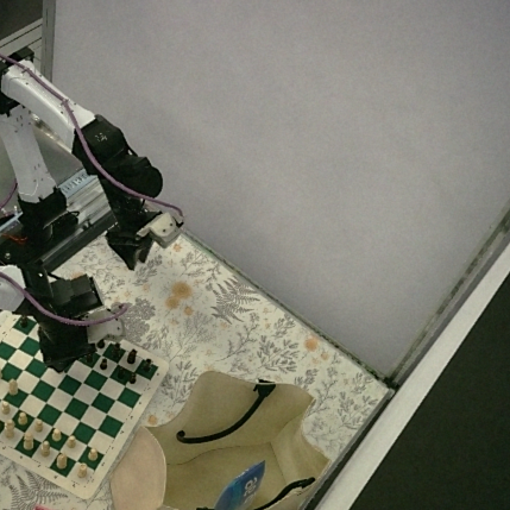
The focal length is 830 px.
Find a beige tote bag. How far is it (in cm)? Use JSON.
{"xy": [161, 458], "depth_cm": 129.1}
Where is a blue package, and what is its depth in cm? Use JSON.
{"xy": [234, 501], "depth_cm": 143.4}
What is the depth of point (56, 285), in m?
1.427
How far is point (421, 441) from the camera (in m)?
2.572
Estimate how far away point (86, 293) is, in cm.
141.4
